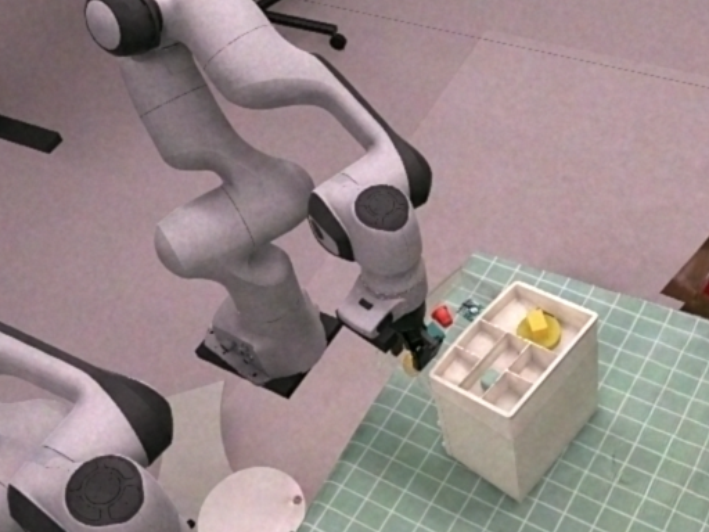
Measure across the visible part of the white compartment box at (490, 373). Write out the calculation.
Real span ≈ 27.6 cm
Edges: (441, 434), (553, 296)
Span in pixels = sqrt((553 - 441)^2 + (434 - 296)^2) = 178 px
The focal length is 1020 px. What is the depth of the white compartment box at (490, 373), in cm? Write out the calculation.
Depth = focal length * real span / span in pixels = 1020 * 27.6 / 178 = 158.2 cm
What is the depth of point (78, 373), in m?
1.043
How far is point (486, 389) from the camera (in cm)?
145.1
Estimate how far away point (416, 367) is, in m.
1.514
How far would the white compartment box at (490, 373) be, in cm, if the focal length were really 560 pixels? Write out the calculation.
Depth = focal length * real span / span in pixels = 560 * 27.6 / 178 = 86.8 cm
